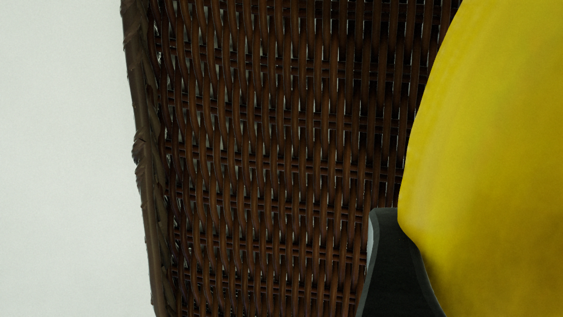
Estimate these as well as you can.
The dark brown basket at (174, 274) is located 6.3 inches from the end effector's fingertips.
